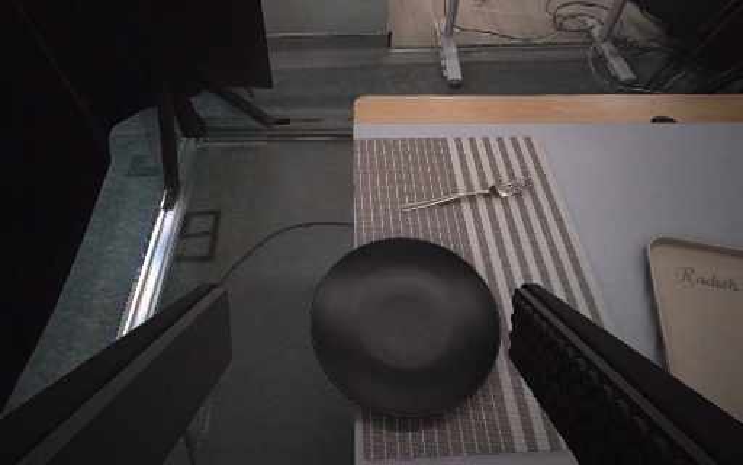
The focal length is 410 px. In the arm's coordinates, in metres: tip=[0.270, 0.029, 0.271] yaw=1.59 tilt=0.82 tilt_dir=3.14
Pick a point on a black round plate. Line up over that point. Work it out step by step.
Black round plate: pixel (366, 311)
Going straight down, the gripper lands at: (364, 458)
Gap right in the image ≈ 0.002 m
Gap up in the image ≈ 0.147 m
Image right, in the arm's axes = (cos(yaw), sin(yaw)) = (cos(1.59), sin(1.59)) = (-0.019, 1.000)
Image up, in the arm's axes = (-sin(yaw), cos(yaw)) = (-1.000, -0.019)
Move = gap right * image right + gap up * image up = 0.002 * (-0.019, 1.000) + 0.147 * (-1.000, -0.019) = (-0.147, -0.001) m
New position = tip + move = (0.270, 0.029) + (-0.147, -0.001) = (0.123, 0.028) m
Length of the move = sqrt((-0.147)^2 + (-0.001)^2) = 0.147 m
Lined up before the move (within 0.02 m)? 0.147 >= 0.02, so no
